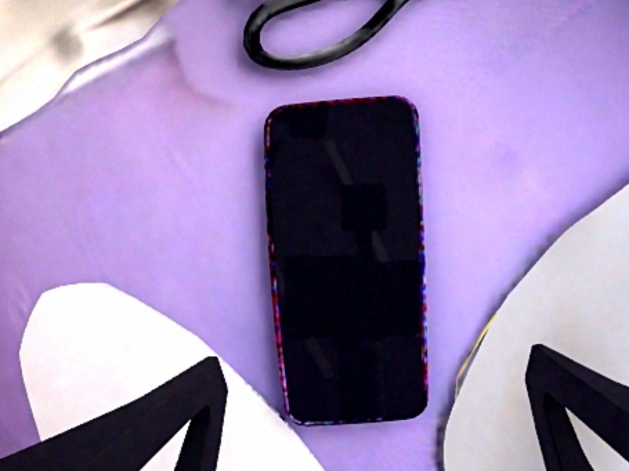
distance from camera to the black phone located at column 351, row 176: 188 millimetres
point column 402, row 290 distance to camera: 189 millimetres
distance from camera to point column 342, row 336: 194 millimetres
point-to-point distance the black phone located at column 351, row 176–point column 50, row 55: 204 millimetres
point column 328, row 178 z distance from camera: 190 millimetres
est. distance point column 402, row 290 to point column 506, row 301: 53 millimetres
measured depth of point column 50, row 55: 211 millimetres
